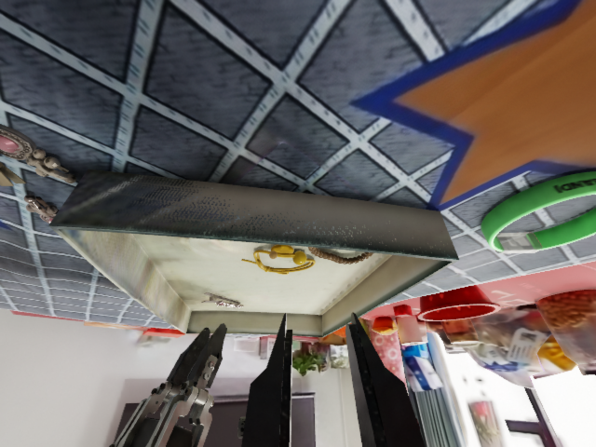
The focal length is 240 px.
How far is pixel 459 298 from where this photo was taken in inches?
20.96

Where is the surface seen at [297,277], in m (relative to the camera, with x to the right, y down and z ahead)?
(0.000, 0.054, 0.241)

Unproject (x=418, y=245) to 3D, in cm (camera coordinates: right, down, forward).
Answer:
(6.9, 1.3, 13.6)

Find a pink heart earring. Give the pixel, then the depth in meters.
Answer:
(20, 142), 0.106 meters

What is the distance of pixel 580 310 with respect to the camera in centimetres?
64.8

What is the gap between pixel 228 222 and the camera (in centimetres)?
12.0

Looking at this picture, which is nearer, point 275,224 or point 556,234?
point 275,224

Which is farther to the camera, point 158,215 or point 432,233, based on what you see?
point 432,233

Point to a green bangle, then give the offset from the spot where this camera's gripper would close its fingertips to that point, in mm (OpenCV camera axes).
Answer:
(570, 190), offset (133, -62, 8)

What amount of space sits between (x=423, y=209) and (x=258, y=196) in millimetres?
105

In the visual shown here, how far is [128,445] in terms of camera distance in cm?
20.2

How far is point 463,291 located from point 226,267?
22.04 inches

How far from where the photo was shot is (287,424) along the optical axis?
75mm

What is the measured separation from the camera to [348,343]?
10.9 cm

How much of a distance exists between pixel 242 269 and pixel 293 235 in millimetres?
118

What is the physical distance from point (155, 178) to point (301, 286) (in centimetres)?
18.7

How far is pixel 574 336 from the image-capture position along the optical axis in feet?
2.147

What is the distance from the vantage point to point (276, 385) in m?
0.083

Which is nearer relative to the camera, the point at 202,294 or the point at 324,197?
the point at 324,197
